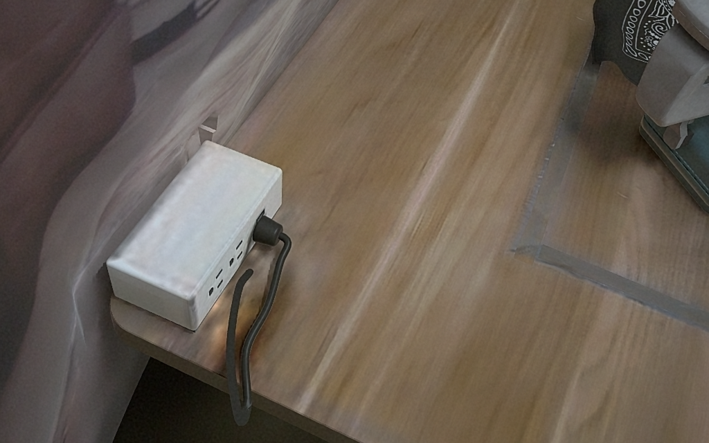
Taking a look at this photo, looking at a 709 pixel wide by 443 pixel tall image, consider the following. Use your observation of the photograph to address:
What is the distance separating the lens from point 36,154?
0.45 m

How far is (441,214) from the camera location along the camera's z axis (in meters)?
0.69

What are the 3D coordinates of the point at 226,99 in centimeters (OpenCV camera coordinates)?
(-10.2, -9.8, 64.6)

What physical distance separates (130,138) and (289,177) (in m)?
0.18

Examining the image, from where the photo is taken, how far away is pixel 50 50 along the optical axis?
41.0 cm

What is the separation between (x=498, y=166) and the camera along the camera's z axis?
2.401 feet

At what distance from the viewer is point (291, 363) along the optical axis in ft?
1.93

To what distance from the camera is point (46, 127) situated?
0.45 metres

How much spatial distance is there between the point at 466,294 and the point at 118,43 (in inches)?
12.87

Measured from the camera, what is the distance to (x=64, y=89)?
44.0 centimetres

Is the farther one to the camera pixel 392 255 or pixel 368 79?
pixel 368 79

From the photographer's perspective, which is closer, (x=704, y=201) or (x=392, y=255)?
(x=392, y=255)

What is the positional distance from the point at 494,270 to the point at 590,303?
8.0 centimetres

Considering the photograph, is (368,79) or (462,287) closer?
(462,287)

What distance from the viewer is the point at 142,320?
59.6 cm

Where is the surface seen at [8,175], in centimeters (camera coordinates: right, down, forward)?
(-18.8, -2.5, 43.9)

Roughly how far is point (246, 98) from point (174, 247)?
0.573 feet
